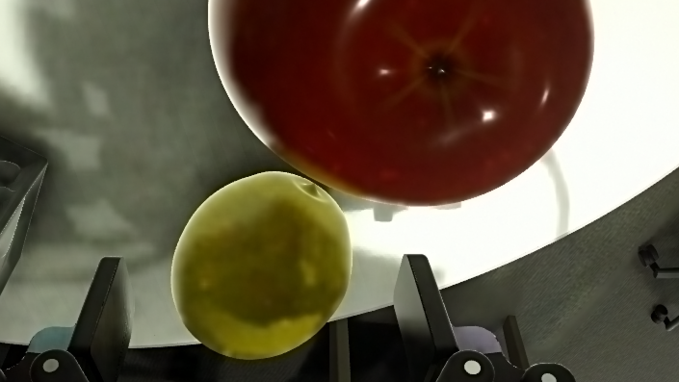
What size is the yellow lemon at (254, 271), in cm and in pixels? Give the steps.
Physical span ≈ 5.7 cm
Edge pixels: (192, 334), (331, 196)
Span in the image = √((331 - 192)² + (334 - 196)²) = 196 px
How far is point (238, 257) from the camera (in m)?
0.123
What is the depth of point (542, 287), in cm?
126.3
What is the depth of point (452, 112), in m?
0.072
